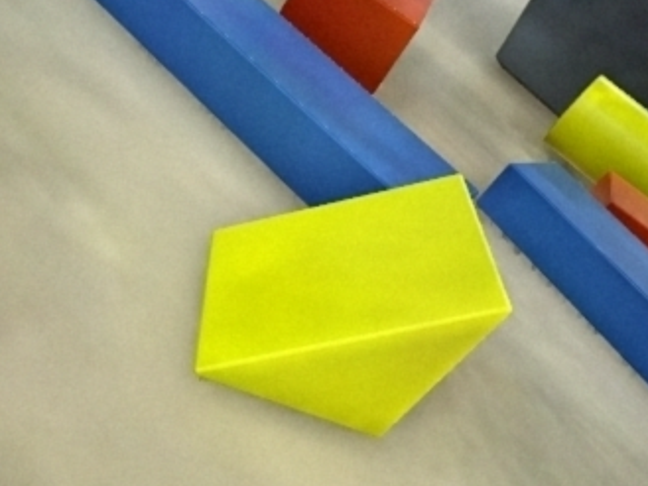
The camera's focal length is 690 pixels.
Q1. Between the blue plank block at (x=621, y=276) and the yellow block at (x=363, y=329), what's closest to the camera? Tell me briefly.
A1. The yellow block.

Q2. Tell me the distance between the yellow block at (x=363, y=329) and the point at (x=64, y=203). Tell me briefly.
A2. Straight line: 0.047 m.

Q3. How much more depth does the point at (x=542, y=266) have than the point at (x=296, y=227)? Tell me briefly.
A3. 0.064 m farther.

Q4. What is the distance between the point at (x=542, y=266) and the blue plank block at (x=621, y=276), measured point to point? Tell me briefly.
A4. Roughly 0.018 m in a straight line.

